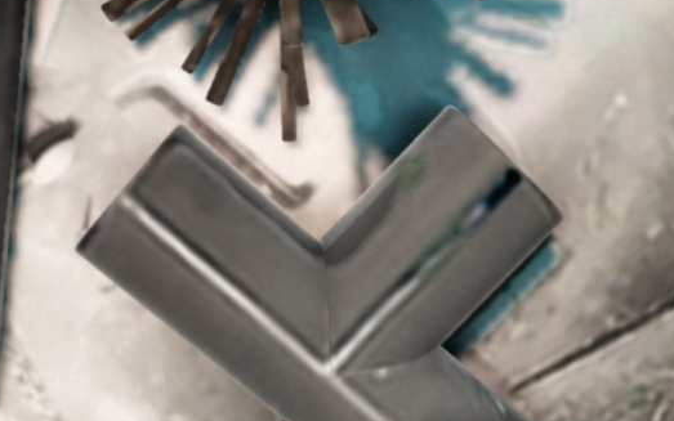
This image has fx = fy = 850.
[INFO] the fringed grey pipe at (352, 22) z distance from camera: 4.1 inches
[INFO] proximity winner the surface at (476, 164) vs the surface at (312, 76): the surface at (476, 164)
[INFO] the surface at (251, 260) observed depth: 5.2 inches
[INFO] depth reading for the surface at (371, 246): 5.3 inches
